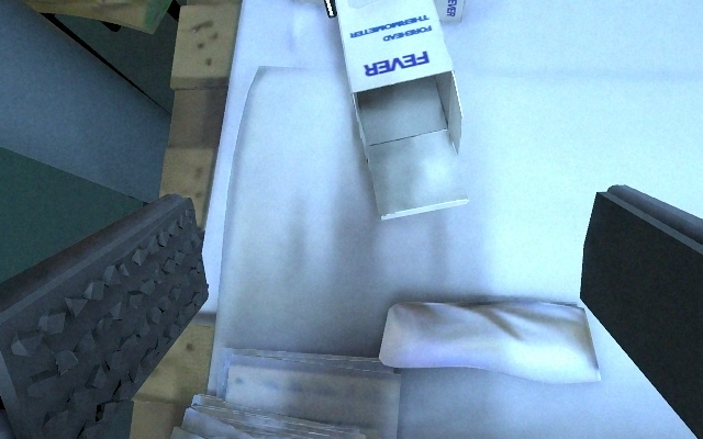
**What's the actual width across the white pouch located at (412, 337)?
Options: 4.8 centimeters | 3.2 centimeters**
4.8 centimeters

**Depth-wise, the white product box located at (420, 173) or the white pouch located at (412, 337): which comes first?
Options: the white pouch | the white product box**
the white product box

